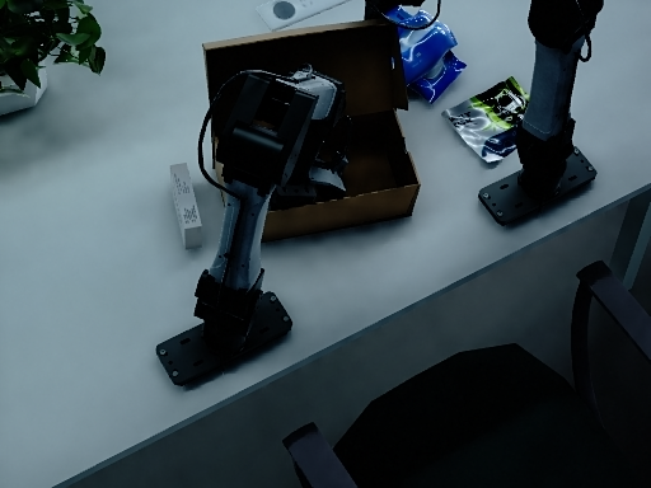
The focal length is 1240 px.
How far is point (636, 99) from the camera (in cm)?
215.1
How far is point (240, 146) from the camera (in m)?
1.54
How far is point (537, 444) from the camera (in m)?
2.16
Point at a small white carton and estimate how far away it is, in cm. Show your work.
Location: (185, 195)
Edge pixels: (176, 164), (195, 247)
Apparent size = sqrt((195 - 176)**2 + (247 - 164)**2) = 85 px
Actual size ~ 13.3 cm
Depth = focal length * actual size / apparent size = 1240 * 13.3 / 85 = 194.0 cm
